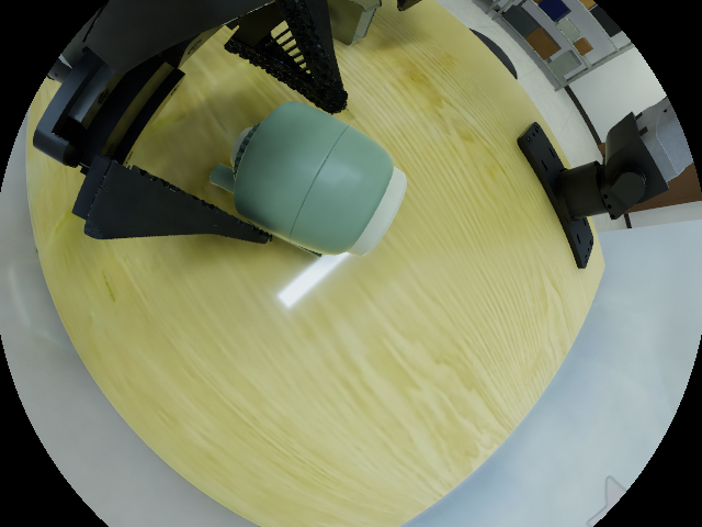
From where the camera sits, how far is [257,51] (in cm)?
8.7

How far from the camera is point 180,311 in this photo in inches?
5.41

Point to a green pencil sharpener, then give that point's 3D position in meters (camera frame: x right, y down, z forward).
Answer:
[295, 181], at (-0.020, -0.029, 0.084)

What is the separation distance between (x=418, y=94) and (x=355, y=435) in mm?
297

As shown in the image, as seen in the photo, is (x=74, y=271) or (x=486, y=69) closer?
(x=74, y=271)

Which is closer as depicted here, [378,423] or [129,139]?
[129,139]

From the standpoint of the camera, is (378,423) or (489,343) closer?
(378,423)

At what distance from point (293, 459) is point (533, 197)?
344 mm

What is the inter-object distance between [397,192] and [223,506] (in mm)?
297

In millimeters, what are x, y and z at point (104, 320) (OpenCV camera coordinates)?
(-192, 44, 120)

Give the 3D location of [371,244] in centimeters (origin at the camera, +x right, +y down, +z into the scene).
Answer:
(0.9, -0.8, 10.4)

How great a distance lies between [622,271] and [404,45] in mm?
498

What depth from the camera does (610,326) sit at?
0.210m

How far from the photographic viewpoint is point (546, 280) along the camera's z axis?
215 mm

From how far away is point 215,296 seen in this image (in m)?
0.144

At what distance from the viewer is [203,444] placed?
0.438 feet

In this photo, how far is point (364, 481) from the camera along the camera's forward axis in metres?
0.161

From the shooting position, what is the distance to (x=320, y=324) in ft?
0.522
